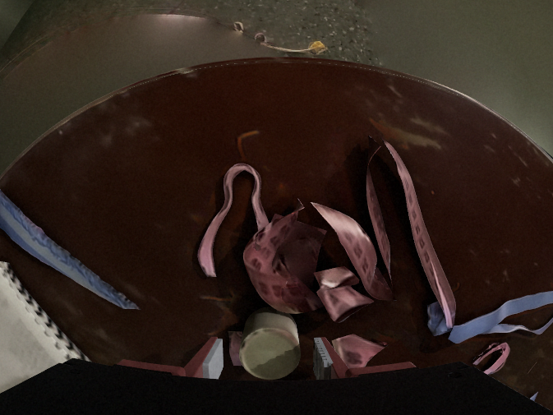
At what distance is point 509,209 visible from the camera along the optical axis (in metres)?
0.210

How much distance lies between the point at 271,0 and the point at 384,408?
1.228 meters

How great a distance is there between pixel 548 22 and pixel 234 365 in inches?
75.79

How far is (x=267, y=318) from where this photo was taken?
18.8 centimetres

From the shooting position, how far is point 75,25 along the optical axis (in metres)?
0.987

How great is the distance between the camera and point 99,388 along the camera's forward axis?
70 millimetres

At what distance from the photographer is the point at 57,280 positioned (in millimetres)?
211

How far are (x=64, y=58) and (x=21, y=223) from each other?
47.20 inches

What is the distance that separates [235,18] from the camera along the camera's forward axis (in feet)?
3.254

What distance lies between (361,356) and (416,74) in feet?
3.605

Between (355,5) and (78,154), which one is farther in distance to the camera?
(355,5)

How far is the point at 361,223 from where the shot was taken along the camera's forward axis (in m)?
0.210

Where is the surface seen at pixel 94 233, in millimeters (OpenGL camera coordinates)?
(-136, -20, -210)

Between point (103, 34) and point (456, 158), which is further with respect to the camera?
point (103, 34)

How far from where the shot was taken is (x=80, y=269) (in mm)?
209

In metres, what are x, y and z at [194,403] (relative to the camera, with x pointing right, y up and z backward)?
(-0.022, -0.052, -0.071)
